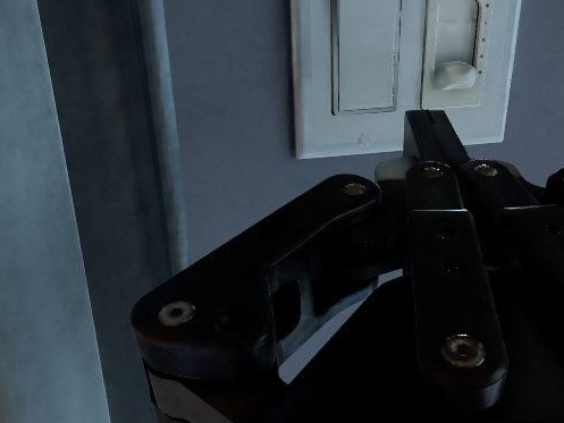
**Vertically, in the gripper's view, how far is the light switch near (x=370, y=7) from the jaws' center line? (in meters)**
Up: 0.019 metres

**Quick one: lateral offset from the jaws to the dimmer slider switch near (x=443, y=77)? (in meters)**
Right: 0.030 metres

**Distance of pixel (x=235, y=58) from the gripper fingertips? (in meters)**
0.123 metres

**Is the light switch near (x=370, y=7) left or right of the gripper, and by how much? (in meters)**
Left: 0.007 metres

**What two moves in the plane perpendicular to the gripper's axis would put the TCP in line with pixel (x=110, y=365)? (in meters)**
Left: 0.127 metres, down: 0.119 metres

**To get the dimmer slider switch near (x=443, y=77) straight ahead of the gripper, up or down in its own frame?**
Down

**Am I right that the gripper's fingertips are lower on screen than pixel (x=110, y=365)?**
No

